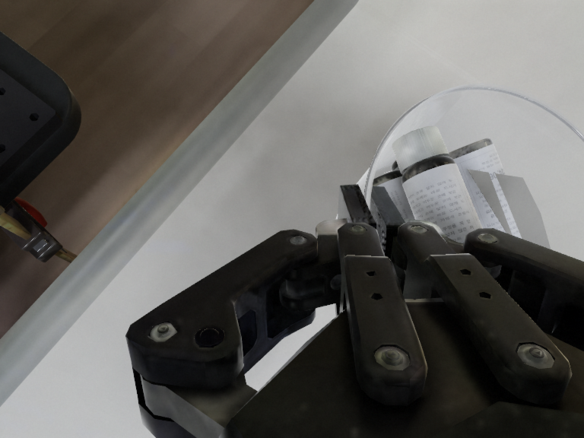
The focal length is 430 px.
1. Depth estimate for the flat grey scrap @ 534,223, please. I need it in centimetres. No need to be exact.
approximately 20cm
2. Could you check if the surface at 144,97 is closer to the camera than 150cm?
yep
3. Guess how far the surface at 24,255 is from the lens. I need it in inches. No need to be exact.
approximately 39in
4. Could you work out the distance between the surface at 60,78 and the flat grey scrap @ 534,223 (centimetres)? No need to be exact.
approximately 33cm
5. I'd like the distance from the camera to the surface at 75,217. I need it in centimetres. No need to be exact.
approximately 101cm
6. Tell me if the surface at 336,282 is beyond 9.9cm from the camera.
yep
